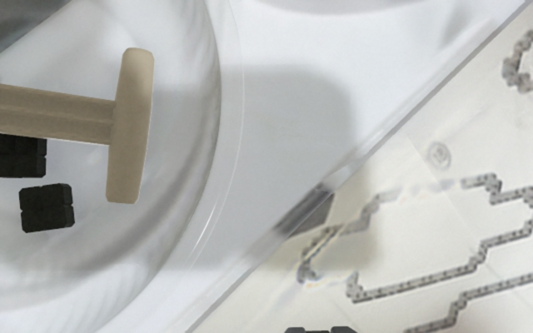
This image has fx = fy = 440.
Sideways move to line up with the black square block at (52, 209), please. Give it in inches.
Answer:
Left: 3.4in
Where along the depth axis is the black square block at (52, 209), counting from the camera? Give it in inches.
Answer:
6.1in
